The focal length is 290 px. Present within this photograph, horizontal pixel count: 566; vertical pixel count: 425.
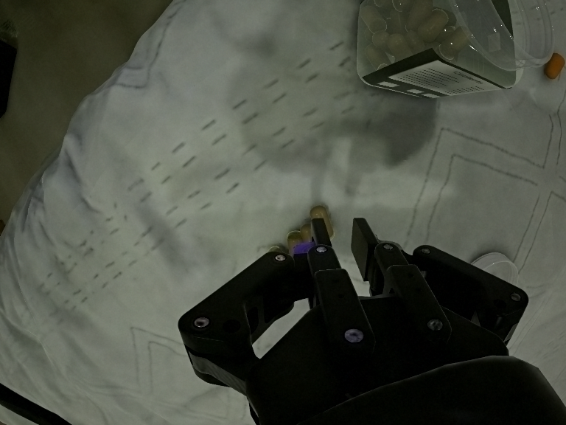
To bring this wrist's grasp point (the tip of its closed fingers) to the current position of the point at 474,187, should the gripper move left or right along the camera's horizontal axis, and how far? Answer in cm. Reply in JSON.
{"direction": "right", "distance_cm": 12.3}

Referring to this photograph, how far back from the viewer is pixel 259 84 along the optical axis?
0.167 meters

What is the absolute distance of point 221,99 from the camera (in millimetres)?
167

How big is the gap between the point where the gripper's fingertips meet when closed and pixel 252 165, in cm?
7.1

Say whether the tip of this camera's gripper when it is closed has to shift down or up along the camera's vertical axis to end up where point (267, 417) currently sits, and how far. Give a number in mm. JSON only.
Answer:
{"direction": "down", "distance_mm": 36}

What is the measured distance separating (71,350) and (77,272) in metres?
0.123

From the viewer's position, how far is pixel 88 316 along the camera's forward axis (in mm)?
238

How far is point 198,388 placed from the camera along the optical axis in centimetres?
25.9

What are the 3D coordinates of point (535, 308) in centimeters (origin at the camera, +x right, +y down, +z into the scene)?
(30.5, 11.5, 23.5)

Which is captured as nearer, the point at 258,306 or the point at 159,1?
the point at 258,306

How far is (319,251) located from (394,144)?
11.5 cm

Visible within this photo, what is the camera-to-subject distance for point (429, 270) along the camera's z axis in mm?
115

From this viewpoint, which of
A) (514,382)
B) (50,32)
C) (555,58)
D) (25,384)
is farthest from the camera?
(50,32)

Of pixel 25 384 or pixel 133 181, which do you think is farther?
pixel 25 384

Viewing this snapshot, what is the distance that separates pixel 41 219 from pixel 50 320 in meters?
0.115

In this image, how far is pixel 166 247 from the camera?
0.195 m

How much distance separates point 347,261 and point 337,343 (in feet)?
0.500

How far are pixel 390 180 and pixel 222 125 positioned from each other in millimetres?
126

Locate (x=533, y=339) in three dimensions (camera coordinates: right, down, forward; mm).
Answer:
(357, 181, 266)

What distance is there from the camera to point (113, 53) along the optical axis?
0.739 meters

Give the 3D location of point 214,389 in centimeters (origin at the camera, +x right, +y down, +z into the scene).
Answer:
(-7.3, 18.7, 25.5)

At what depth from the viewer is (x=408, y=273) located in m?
0.096

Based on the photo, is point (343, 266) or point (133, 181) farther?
point (343, 266)

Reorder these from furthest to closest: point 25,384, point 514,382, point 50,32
1. point 50,32
2. point 25,384
3. point 514,382

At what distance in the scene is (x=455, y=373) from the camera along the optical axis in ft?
0.117

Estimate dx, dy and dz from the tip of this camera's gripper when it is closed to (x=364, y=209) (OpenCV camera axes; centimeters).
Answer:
(2.8, -1.5, 3.6)

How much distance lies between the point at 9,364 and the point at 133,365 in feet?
0.875
